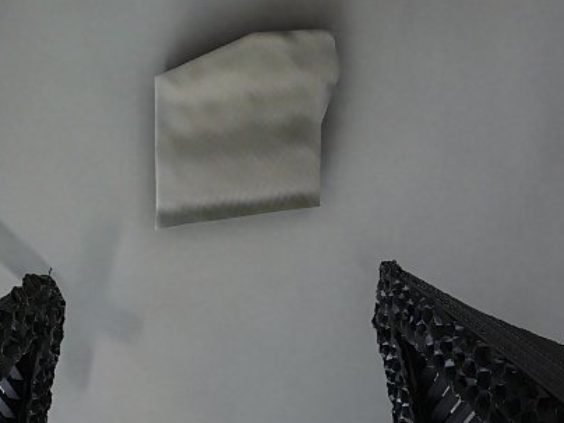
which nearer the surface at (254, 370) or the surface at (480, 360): The surface at (480, 360)
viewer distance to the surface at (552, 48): 17 centimetres
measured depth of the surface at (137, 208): 14 centimetres
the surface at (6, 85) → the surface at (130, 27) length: 6 centimetres
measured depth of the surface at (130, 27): 13 centimetres
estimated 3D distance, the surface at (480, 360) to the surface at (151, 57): 14 centimetres
